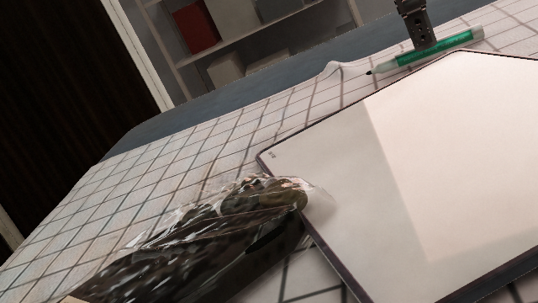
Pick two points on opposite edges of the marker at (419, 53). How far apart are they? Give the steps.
Real size: about 12.3 cm
Edge pixels: (365, 74), (483, 29)
Size in the image = sqrt((483 - 365)^2 + (74 - 29)^2) = 126 px
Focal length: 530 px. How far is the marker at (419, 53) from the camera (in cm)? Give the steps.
Depth = focal length * real size / size in the image = 530 * 12.3 / 126 = 51.7 cm
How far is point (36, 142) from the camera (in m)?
1.197
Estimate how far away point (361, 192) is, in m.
0.344
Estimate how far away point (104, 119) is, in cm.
133.2
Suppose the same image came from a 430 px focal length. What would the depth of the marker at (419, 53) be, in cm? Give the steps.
Depth = focal length * real size / size in the image = 430 * 12.3 / 126 = 42.0 cm
